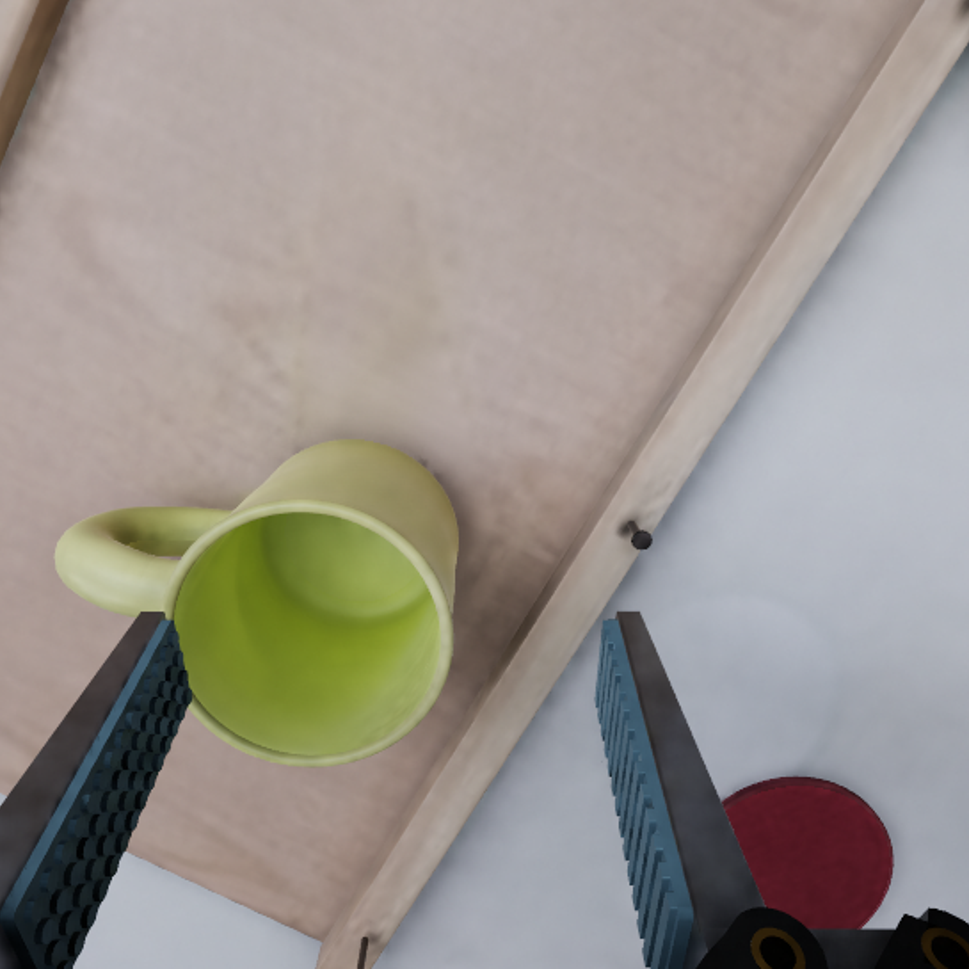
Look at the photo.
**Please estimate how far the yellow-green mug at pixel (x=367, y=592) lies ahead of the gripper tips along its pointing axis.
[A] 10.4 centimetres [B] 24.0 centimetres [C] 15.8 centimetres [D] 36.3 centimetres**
A

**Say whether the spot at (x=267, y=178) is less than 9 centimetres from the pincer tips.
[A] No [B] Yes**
A

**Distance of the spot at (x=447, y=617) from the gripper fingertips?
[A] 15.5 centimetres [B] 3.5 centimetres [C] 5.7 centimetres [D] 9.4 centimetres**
B

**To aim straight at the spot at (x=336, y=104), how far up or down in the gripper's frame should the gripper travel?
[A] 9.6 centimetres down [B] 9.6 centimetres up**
B

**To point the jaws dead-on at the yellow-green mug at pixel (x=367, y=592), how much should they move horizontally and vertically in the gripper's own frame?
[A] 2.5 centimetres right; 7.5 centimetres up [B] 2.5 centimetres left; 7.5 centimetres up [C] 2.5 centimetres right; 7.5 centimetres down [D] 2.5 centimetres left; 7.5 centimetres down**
D

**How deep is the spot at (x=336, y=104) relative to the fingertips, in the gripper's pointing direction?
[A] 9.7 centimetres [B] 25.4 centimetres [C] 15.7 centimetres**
C

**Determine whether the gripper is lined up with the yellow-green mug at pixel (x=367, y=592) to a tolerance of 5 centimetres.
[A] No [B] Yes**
A

